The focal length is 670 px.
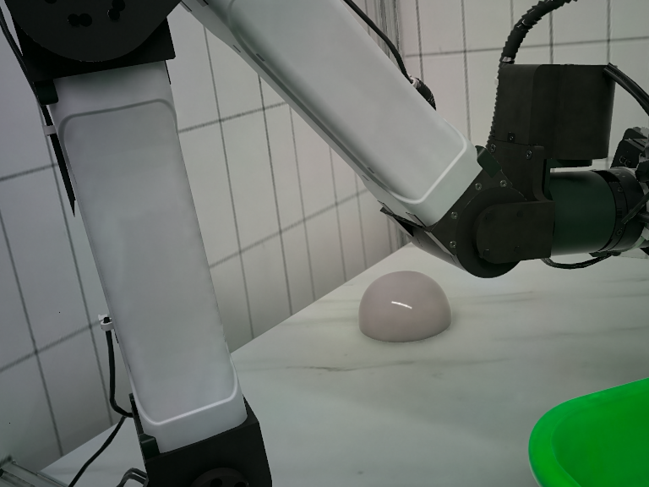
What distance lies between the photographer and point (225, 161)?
0.825 m

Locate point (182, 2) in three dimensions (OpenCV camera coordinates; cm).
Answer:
(-7.2, -12.3, 34.9)

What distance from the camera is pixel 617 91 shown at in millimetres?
910

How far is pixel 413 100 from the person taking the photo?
367 millimetres

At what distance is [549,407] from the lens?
1.976 feet

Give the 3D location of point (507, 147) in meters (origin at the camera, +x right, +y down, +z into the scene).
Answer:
(0.118, -0.062, 0.429)

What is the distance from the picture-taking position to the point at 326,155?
99.1 centimetres

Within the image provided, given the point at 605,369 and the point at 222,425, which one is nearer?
the point at 222,425

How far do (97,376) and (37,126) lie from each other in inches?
10.19

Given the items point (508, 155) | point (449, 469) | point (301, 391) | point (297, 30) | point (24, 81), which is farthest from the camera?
point (301, 391)

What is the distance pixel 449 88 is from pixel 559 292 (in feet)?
1.276

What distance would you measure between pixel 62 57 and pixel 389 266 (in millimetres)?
759

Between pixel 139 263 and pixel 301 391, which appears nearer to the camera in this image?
pixel 139 263

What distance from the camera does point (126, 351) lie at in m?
0.350

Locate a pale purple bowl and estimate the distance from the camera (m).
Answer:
[415,308], 0.761 m

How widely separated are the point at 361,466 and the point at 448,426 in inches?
3.58

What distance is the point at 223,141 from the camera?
32.27 inches

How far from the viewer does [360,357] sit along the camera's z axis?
2.444ft
